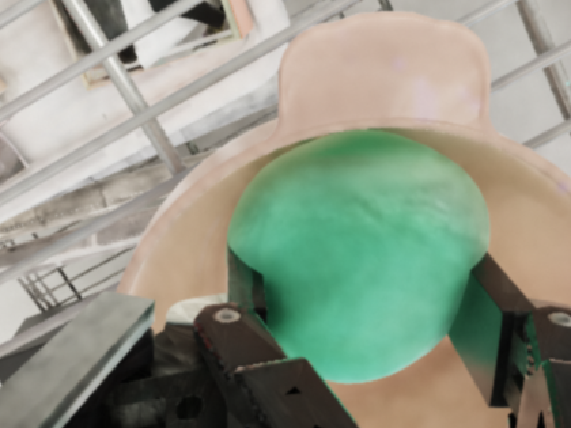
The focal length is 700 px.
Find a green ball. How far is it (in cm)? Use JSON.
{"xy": [336, 256], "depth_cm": 13.4}
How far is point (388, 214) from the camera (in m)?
0.13
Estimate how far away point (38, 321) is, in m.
0.83
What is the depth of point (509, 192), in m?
0.18
